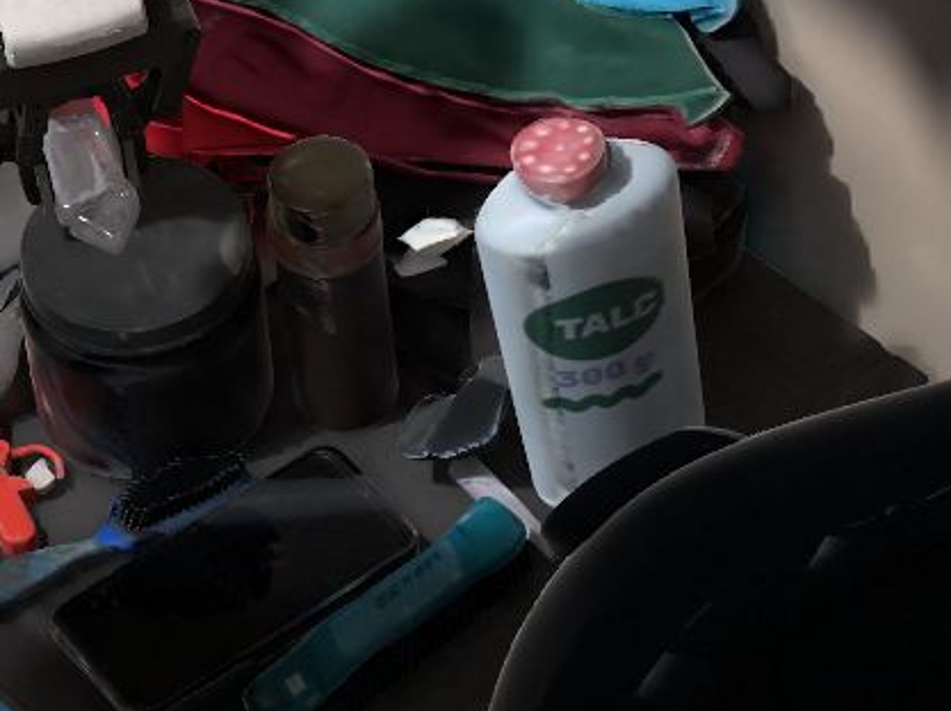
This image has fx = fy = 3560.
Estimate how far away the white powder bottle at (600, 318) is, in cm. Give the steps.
Actual span ≈ 9.7 cm
Edges: (499, 342), (690, 298)
Span in pixels = √((690 - 499)² + (342 - 298)²) = 196 px
Depth = focal length · actual span / span in pixels = 3560 · 9.7 / 196 = 176.2 cm
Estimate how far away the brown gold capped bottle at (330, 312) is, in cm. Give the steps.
Actual span ≈ 5.4 cm
Edges: (283, 317), (389, 307)
Span in pixels = √((389 - 283)² + (317 - 307)²) = 106 px
Depth = focal length · actual span / span in pixels = 3560 · 5.4 / 106 = 181.4 cm
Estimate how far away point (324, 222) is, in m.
1.715
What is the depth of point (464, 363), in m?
1.823
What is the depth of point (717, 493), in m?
1.527
